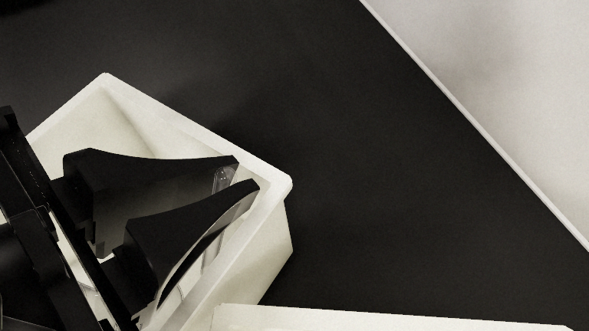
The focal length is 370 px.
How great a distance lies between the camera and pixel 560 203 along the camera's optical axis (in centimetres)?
29.7

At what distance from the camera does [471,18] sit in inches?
12.06

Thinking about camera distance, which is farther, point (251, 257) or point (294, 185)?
point (294, 185)

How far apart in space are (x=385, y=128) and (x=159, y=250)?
274 millimetres

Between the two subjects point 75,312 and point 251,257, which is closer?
point 75,312

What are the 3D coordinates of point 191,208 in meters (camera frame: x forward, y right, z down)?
(0.149, -0.042, 0.017)

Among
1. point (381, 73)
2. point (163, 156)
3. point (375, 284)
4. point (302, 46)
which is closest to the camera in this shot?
point (375, 284)

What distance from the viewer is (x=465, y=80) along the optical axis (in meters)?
0.342

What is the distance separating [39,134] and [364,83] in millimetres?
288

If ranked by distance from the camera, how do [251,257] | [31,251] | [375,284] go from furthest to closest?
1. [375,284]
2. [251,257]
3. [31,251]

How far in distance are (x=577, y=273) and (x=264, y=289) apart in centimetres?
23.6

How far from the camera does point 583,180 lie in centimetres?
27.0

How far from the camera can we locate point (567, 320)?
0.861 feet

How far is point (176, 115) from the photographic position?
22.8 cm

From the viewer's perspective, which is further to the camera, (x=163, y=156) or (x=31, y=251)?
(x=163, y=156)

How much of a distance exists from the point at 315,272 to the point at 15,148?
0.211 metres

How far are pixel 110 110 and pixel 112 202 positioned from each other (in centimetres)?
14.7

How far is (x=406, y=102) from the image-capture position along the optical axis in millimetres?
370

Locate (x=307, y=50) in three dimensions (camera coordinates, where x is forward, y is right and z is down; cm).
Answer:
(41.5, 1.4, -12.9)

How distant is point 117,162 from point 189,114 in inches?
9.52

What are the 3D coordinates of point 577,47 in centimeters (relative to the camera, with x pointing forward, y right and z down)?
(23.5, 18.1, -7.6)

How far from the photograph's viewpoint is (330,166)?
0.337m

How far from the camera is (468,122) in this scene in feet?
1.160
